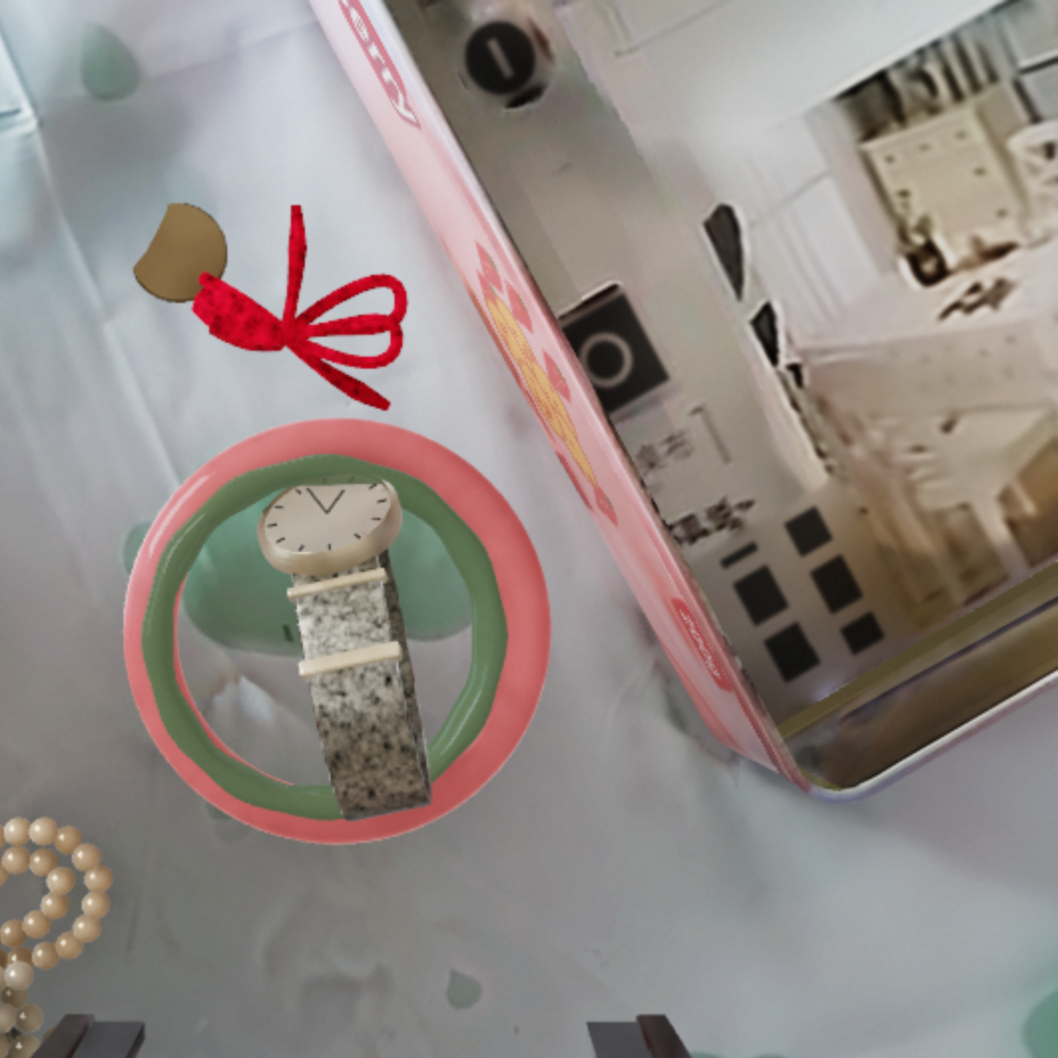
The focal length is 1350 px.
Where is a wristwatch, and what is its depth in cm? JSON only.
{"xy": [367, 692], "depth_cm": 23.3}
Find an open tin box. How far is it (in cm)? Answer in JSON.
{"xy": [993, 656], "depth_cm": 26.9}
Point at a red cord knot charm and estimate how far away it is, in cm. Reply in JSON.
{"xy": [188, 269], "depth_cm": 26.9}
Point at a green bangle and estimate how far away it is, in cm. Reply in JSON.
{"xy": [204, 756], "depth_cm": 25.0}
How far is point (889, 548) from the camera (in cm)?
28.6
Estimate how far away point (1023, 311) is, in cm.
28.5
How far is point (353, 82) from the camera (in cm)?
27.3
